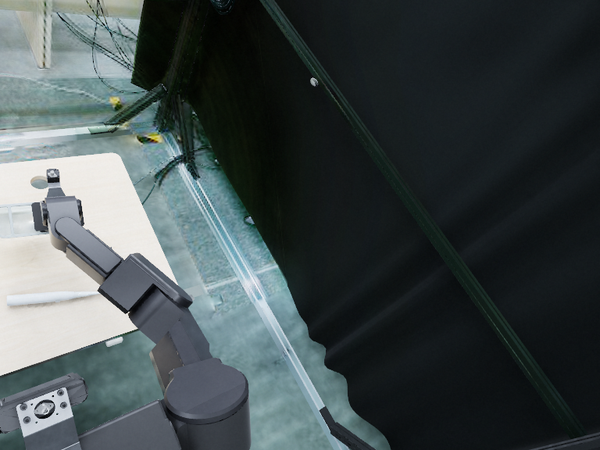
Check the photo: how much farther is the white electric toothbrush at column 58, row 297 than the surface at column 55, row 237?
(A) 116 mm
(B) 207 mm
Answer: B
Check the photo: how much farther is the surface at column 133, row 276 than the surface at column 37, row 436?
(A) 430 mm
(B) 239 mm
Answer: A
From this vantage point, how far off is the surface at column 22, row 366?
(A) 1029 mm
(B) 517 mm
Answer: A
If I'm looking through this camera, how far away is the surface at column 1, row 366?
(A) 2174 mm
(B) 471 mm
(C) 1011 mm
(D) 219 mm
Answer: C
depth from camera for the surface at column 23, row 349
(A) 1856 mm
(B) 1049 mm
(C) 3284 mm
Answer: B
